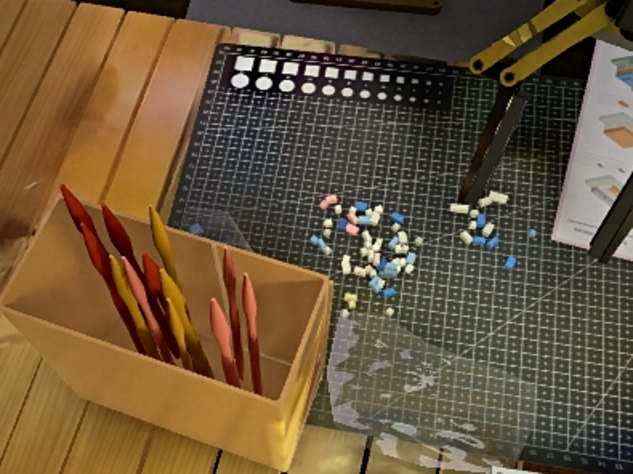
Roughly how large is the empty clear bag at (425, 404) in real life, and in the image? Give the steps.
Physical span ≈ 12.8 cm
Endpoints: (328, 358), (522, 450)
Apparent span = √((522 - 328)² + (450 - 358)²) = 215 px
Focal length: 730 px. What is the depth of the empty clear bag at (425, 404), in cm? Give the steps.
Distance = focal length × physical span / apparent span = 730 × 12.8 / 215 = 43.5 cm
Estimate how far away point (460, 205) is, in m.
0.510
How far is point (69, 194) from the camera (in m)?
0.323
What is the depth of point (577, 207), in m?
0.508
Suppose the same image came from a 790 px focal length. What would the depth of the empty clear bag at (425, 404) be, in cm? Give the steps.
Distance = focal length × physical span / apparent span = 790 × 12.8 / 215 = 47.0 cm
